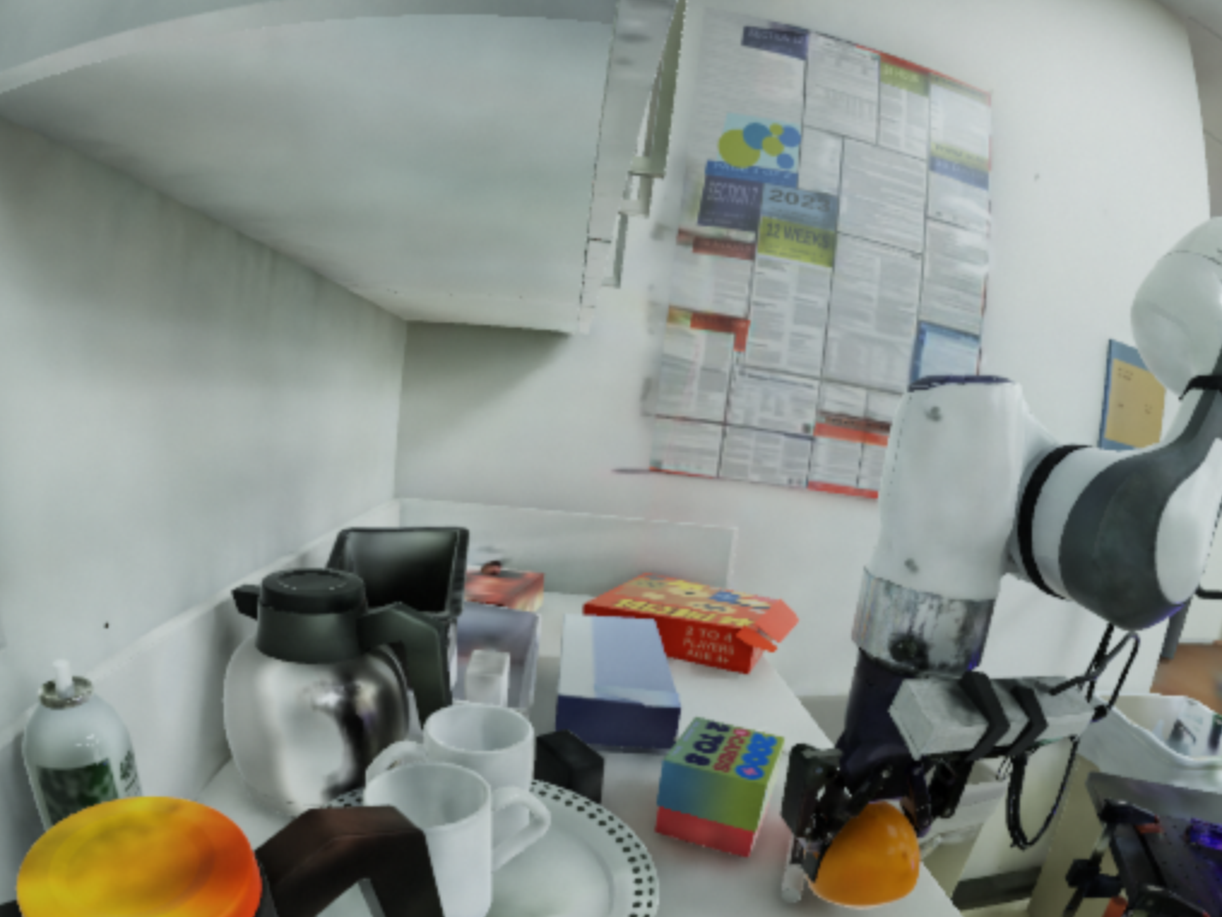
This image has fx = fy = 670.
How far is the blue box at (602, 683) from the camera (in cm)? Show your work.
True size ≈ 12.4 cm
Edge pixels: (558, 681), (675, 688)
Size in pixels = √((675 − 558)² + (688 − 681)²) = 117 px
Depth = focal length × true size / size in pixels = 670 × 12.4 / 117 = 71.0 cm
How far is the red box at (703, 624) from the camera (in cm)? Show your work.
True size ≈ 29.2 cm
Edge pixels: (589, 601), (781, 641)
Size in pixels = √((781 − 589)² + (641 − 601)²) = 196 px
Depth = focal length × true size / size in pixels = 670 × 29.2 / 196 = 99.8 cm
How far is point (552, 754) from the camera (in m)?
0.547
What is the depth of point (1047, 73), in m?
1.087
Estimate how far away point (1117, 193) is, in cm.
116.7
